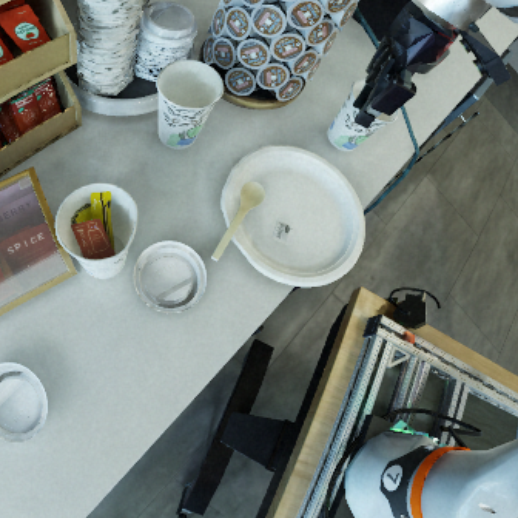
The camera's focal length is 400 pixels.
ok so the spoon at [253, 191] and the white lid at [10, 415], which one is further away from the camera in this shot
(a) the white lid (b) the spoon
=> b
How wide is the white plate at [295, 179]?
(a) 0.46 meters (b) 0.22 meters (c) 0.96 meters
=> b
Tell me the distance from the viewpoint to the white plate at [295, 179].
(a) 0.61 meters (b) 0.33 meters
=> a
